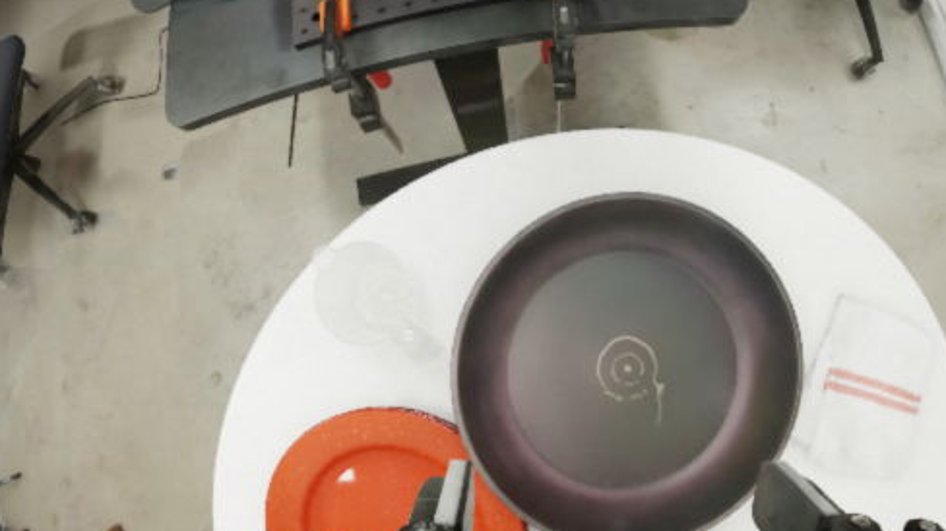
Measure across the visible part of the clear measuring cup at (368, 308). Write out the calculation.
Physical size ≈ 8.6 cm
Edge pixels: (328, 329), (418, 284)
Apparent size = sqrt((418 - 328)^2 + (329 - 284)^2) = 101 px
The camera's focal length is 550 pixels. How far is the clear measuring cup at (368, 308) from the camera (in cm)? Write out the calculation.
Distance = focal length * physical size / apparent size = 550 * 8.6 / 101 = 46.8 cm
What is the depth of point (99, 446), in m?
1.255
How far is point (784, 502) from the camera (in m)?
0.134
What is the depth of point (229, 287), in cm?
123.3
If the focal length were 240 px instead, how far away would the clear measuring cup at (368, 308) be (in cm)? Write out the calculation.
Distance = focal length * physical size / apparent size = 240 * 8.6 / 101 = 20.4 cm
